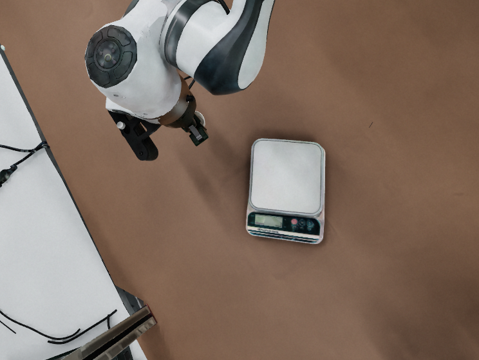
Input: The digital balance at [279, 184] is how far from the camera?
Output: 74.8 centimetres
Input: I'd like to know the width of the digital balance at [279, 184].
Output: 14.6 centimetres
